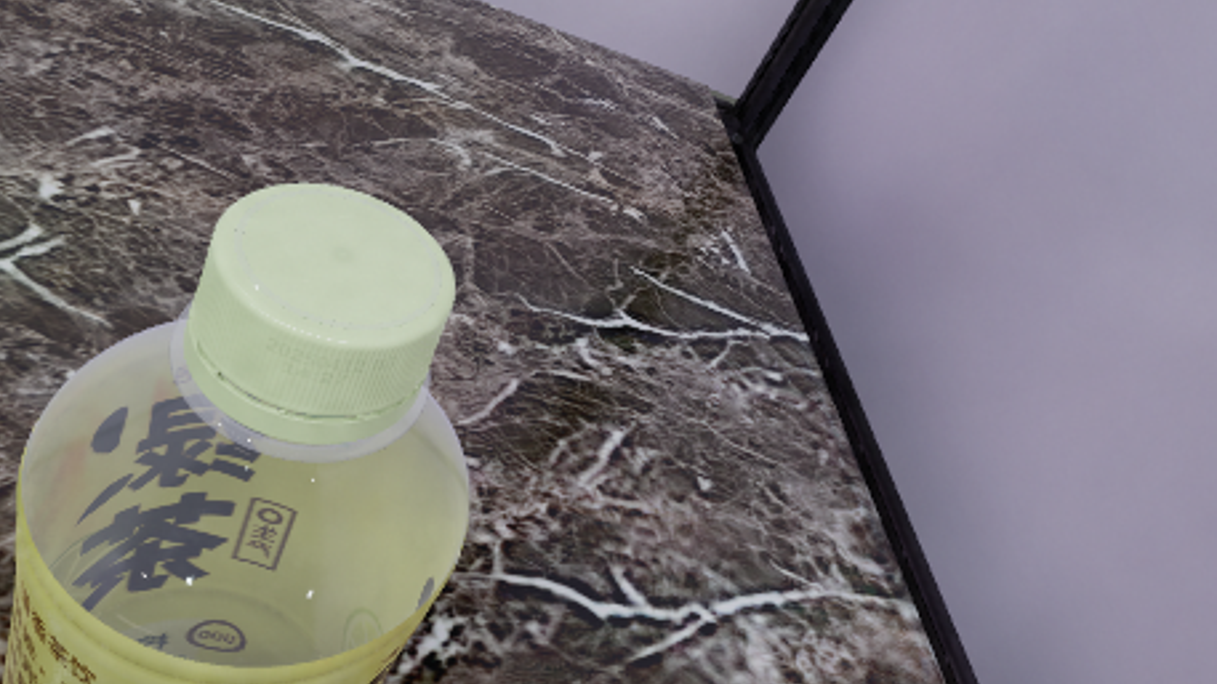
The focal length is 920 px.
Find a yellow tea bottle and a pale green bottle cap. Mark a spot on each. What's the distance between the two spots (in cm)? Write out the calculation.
Yellow tea bottle: at (198, 586), depth ≈ 11.4 cm
Pale green bottle cap: at (243, 328), depth ≈ 10.3 cm
Gap across the image ≈ 3.4 cm
Depth gap = 11.4 − 10.3 = 1.1 cm
Total distance = √(gap across the image² + depth gap²) = √(3.4² + 1.1²) = 3.6 cm
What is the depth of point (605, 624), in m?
0.35
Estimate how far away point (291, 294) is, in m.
0.10
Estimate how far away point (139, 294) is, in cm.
35.9
